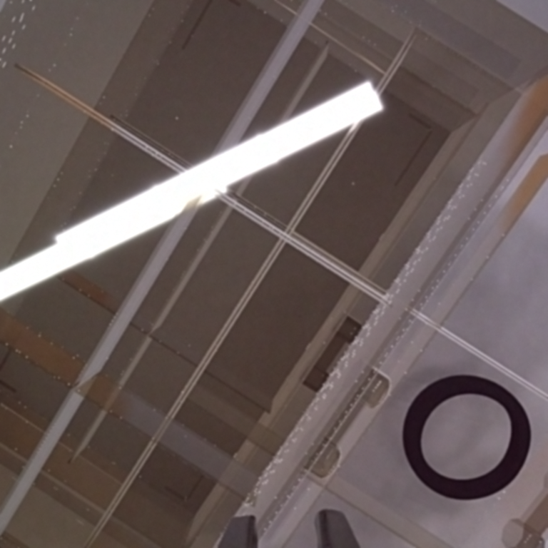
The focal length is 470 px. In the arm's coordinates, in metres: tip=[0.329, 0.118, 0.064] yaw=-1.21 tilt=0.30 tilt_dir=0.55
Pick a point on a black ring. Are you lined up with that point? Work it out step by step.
Black ring: pixel (415, 413)
Spot straight below the gripper: (290, 463)
Offset right in the image ~ 0.044 m
Offset up in the image ~ -0.010 m (measured in the arm's xy plane; from this camera angle, the point appears above the landing spot)
Image right, in the arm's axes = (cos(yaw), sin(yaw)) = (cos(-1.21), sin(-1.21)) = (0.353, -0.936)
Image up, in the arm's axes = (-sin(yaw), cos(yaw)) = (0.936, 0.353)
Move = offset right * image right + offset up * image up = 0.044 * (0.353, -0.936) + (-0.010) * (0.936, 0.353) = (0.006, -0.045) m
Goal = tip + move = (0.329, 0.118) + (0.006, -0.045) = (0.335, 0.073) m
Length of the move = sqrt(0.006**2 + (-0.045)**2) = 0.045 m
Lined up (within 0.02 m)? 0.045 >= 0.02, so no
